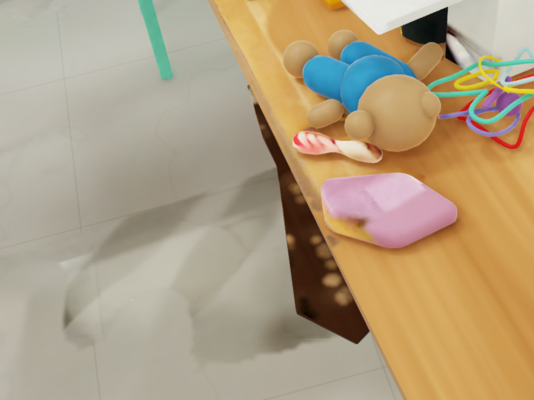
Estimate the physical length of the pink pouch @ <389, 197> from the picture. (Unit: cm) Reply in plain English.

I'd put the pink pouch @ <389, 197> at 15.7 cm.

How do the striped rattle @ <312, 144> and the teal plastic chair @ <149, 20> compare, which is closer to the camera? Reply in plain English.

The striped rattle is nearer the lens.

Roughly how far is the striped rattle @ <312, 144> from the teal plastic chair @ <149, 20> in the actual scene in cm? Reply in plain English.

Estimated: 126.4 cm.

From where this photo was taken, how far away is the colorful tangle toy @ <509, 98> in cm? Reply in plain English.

104.5 cm or so.

